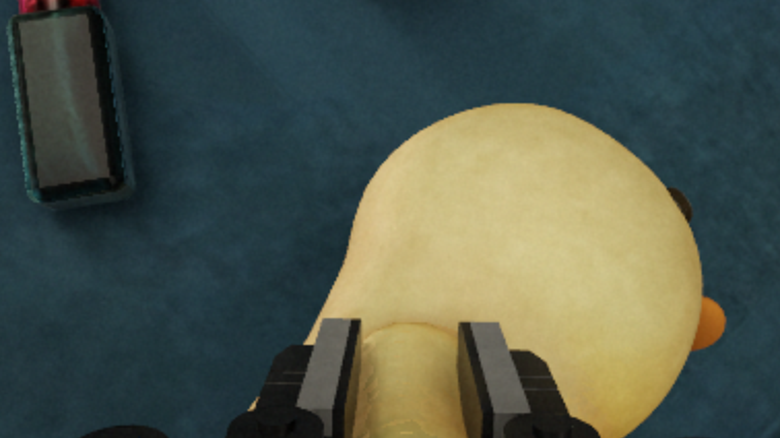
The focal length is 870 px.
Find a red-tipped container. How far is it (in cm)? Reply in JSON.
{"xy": [54, 124], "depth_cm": 32.1}
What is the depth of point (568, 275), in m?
0.18
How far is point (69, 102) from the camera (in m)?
0.32
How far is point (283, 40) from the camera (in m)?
0.38
